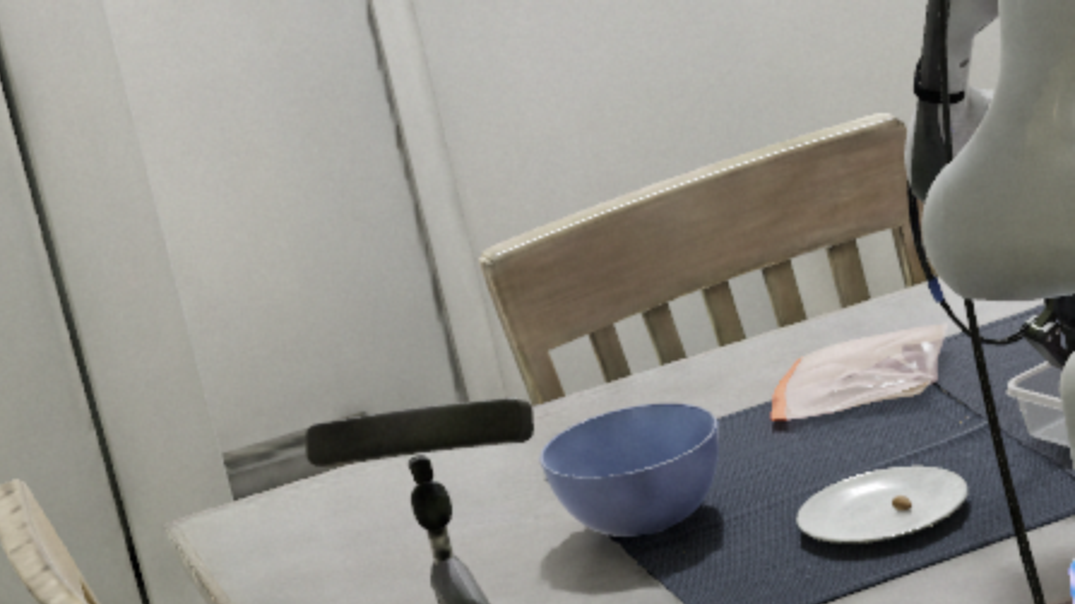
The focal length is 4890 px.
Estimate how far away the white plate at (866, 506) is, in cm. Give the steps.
Real size: about 13.9 cm
Edge pixels: (797, 522), (966, 488)
Size in the image = sqrt((966 - 797)^2 + (522 - 488)^2) = 172 px
Depth = focal length * real size / size in the image = 4890 * 13.9 / 172 = 395.2 cm
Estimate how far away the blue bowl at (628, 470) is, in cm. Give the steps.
Real size: about 14.1 cm
Edge pixels: (544, 470), (716, 470)
Size in the image = 716 - 544 = 172 px
Depth = focal length * real size / size in the image = 4890 * 14.1 / 172 = 400.9 cm
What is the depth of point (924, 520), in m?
3.915
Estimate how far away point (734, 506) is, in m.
4.049
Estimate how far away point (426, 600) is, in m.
4.018
